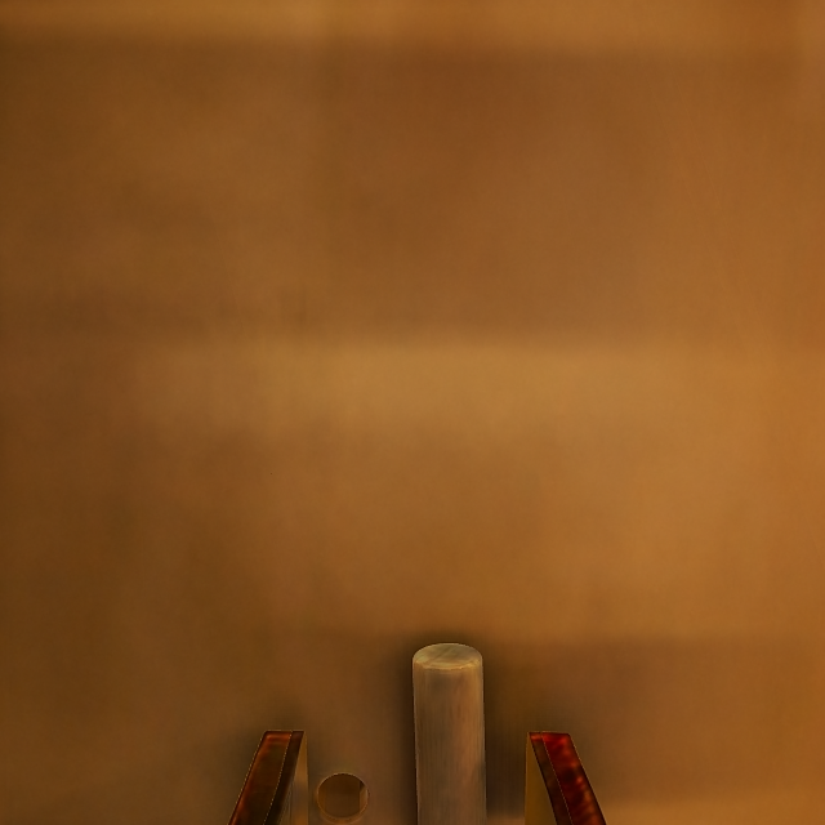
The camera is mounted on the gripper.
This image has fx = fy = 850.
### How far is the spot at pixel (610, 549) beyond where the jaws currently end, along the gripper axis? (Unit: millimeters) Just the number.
6

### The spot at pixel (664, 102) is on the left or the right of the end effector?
right

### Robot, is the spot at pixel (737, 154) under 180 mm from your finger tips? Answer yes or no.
yes

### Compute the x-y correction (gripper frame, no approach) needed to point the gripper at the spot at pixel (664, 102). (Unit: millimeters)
right 39, then up 112

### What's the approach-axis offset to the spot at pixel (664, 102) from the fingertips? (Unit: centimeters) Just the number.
0.6

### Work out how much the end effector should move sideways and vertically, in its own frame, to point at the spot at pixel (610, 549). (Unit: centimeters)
right 3.3, then up 3.9

